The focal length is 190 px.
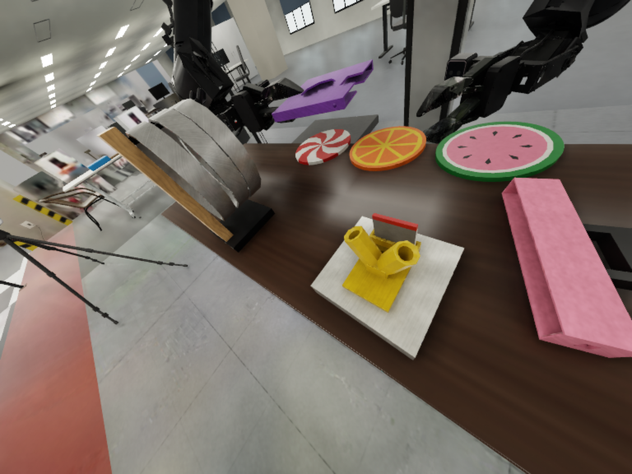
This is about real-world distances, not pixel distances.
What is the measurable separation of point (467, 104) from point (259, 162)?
46.7 centimetres

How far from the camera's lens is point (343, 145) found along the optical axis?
0.392 meters

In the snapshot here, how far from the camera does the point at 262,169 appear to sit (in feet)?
1.524

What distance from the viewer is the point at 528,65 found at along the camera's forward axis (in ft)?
1.024

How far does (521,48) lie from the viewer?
0.351 meters

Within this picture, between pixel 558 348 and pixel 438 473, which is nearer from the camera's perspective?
pixel 558 348

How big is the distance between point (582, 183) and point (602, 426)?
22.1cm

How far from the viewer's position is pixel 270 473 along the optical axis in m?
0.781

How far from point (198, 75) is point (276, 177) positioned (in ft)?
0.863

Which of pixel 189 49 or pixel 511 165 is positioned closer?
pixel 511 165

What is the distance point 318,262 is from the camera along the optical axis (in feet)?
0.803

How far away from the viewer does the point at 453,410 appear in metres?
0.133

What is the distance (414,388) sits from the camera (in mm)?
146

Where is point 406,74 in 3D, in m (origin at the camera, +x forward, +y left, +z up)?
(0.621, -0.305, 0.545)

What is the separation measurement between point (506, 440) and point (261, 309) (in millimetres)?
1293

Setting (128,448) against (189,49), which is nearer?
(189,49)

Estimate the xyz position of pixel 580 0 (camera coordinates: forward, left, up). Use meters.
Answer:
(0.266, -0.380, 0.340)
